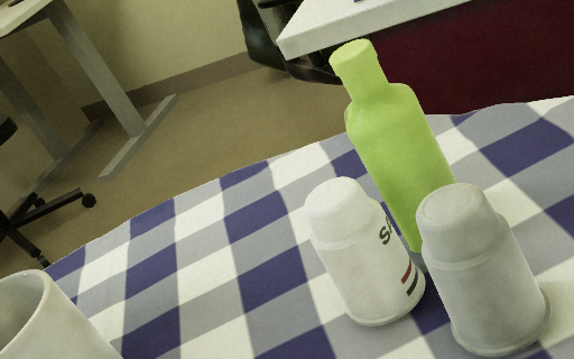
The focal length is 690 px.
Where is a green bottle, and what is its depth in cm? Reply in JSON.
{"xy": [383, 149], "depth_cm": 34.3}
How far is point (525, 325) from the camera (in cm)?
29.4
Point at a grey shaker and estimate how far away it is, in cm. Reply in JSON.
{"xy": [448, 221], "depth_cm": 27.5}
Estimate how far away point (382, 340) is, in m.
0.341
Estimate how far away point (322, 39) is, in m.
0.803
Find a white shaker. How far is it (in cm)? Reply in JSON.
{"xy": [368, 293], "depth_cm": 34.1}
